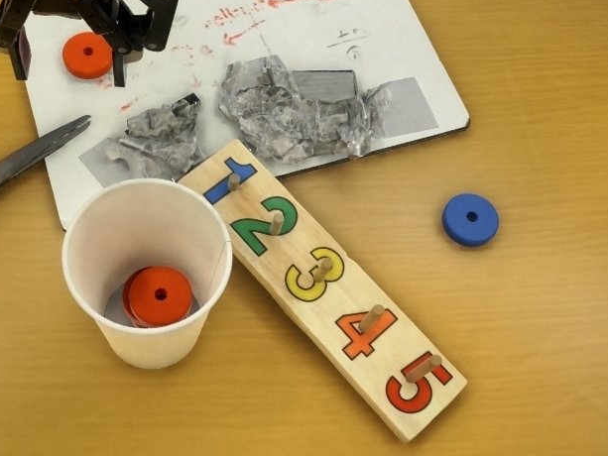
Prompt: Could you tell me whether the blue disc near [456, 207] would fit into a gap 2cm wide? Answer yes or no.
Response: no

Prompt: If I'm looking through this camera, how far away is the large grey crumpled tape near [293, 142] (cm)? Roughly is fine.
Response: 60cm

